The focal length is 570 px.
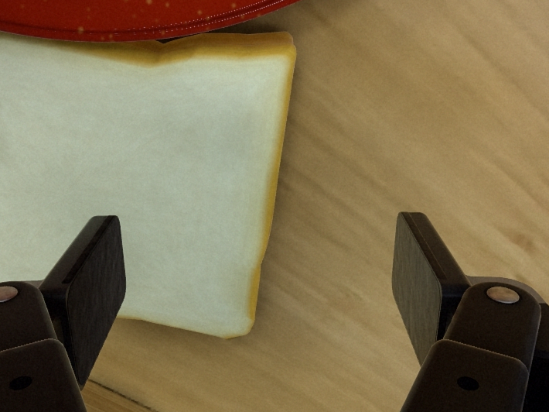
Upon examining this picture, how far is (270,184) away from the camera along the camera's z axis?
178mm

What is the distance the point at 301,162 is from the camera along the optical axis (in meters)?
0.199

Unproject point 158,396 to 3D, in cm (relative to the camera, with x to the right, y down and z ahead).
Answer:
(-5.1, 8.5, 25.4)

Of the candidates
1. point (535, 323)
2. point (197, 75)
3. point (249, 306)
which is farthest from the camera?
point (249, 306)

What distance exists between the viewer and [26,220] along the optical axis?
188 millimetres

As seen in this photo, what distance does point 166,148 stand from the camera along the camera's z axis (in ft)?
0.564

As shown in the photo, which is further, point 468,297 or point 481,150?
point 481,150

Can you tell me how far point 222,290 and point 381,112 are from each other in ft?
0.270

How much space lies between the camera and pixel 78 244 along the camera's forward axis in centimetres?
11.7

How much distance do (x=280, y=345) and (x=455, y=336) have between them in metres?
0.166

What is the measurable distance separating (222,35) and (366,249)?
3.81 inches

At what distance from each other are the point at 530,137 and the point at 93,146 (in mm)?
145

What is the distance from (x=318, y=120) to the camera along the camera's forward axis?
19.2cm

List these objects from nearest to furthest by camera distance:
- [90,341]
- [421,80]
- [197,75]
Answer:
1. [90,341]
2. [197,75]
3. [421,80]

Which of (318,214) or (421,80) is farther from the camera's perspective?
(318,214)

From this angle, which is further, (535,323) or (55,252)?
(55,252)

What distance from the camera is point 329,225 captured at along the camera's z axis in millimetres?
212

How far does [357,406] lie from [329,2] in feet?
0.581

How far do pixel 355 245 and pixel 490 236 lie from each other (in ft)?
0.168

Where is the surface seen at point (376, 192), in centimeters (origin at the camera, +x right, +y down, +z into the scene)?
(3.7, -0.5, 20.6)

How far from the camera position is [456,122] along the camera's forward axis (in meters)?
0.194

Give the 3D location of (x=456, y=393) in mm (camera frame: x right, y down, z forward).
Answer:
(20, 21, 64)

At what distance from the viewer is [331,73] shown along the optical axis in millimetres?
184
